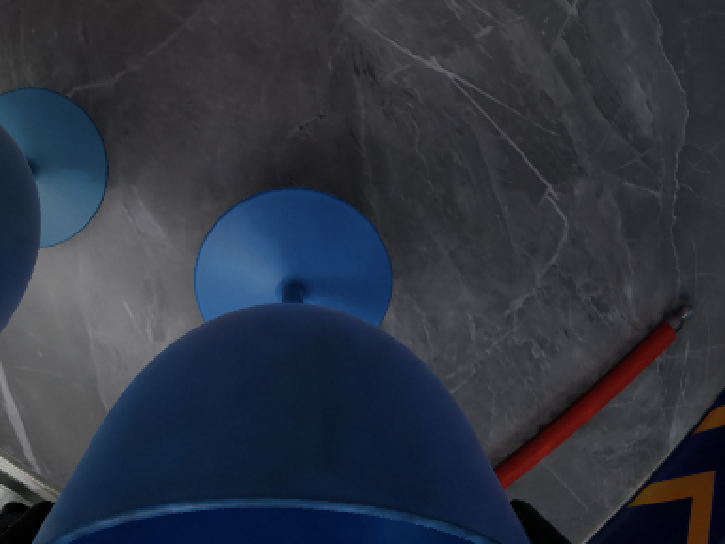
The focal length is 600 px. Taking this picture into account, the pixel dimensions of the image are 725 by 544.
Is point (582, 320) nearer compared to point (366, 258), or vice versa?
point (366, 258)

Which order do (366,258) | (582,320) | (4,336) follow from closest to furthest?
1. (366,258)
2. (4,336)
3. (582,320)

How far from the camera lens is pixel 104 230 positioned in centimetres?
25.8

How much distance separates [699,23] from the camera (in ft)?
0.969

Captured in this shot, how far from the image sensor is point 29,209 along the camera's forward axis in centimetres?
13.4

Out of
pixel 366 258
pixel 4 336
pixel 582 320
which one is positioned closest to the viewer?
pixel 366 258

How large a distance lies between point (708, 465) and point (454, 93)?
14.53 inches

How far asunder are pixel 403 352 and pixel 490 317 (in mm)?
218

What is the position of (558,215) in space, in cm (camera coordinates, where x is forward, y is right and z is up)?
(30.8, 10.4, 2.9)

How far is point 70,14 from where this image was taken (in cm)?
22.5

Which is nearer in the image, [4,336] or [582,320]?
[4,336]

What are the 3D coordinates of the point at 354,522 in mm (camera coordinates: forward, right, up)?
(145, -1, -64)

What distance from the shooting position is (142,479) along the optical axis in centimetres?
6.2

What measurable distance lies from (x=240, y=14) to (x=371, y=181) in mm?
97

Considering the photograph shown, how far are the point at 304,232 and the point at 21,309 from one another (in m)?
0.153

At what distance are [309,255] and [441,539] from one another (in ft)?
0.390

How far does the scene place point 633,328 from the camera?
344mm

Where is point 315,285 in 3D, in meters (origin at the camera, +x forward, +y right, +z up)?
(0.220, -0.017, -0.005)

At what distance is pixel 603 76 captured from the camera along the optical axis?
29.1cm

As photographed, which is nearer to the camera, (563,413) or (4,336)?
(4,336)

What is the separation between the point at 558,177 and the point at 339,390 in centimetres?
25.2

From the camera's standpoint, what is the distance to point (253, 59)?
0.251m

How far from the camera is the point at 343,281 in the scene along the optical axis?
222mm
